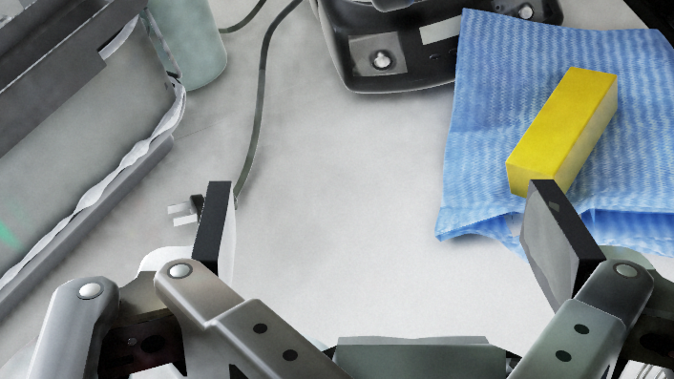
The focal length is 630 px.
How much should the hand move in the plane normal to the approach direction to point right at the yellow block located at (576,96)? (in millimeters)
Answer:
128 millimeters to the right; 34 millimeters down.
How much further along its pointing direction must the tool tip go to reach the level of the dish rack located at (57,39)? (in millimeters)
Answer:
232 millimeters.
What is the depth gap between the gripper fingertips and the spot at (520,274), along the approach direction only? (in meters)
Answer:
0.09 meters.
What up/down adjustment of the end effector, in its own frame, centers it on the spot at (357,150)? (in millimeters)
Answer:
92 millimeters down.
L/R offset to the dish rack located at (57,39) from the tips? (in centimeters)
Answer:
19 centimeters to the left.
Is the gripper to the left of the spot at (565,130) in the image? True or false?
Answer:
True.
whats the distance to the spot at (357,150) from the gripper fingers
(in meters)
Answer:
0.22 meters.
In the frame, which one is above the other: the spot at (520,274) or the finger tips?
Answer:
The finger tips.
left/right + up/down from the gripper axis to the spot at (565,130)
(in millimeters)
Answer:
117 millimeters to the right; 45 millimeters down.
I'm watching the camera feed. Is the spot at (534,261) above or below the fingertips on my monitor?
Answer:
Below.
